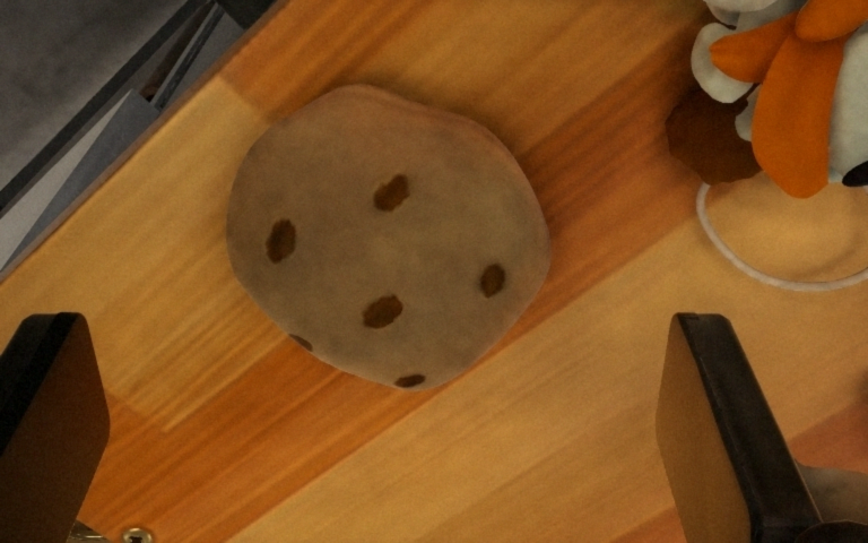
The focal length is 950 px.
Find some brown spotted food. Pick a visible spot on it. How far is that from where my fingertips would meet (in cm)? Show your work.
Where the fingertips would meet: at (383, 318), depth ≈ 13.7 cm
Brown spotted food: at (363, 195), depth ≈ 13.7 cm
Ahead = object depth - fingertip depth = 13.7 - 13.7 = 0.0 cm
Right of the fingertips ≈ -0.3 cm
Down from the fingertips ≈ -1.8 cm
Total distance = sqrt(ahead^2 + right^2 + down^2) = sqrt(0.0^2 + (-0.3)^2 + (-1.8)^2) = 1.8 cm
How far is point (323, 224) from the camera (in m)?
0.139
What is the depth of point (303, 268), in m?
0.142
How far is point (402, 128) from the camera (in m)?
0.146
